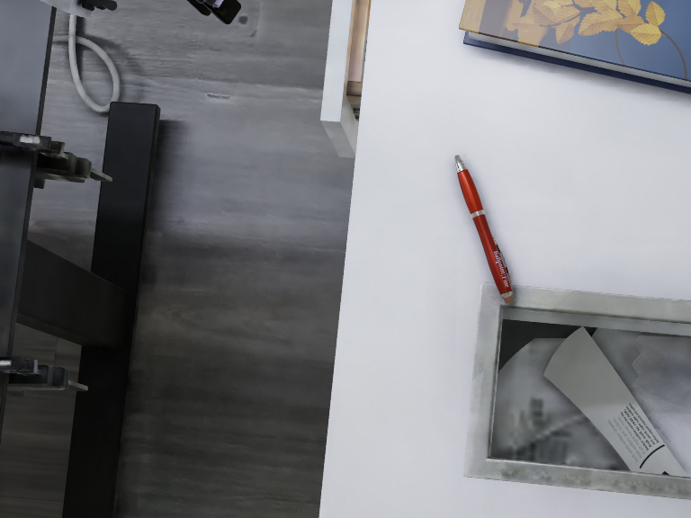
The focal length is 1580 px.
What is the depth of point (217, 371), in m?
2.239
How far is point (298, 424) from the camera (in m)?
2.216
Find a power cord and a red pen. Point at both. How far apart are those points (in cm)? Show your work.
Power cord: at (72, 49), depth ≈ 231.0 cm
Red pen: at (472, 192), depth ≈ 134.4 cm
Offset across the image ≈ 56.5 cm
Depth offset = 231.0 - 134.4 = 96.6 cm
Total distance = √(offset across the image² + depth offset²) = √(56.5² + 96.6²) = 111.9 cm
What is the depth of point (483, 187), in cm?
135.7
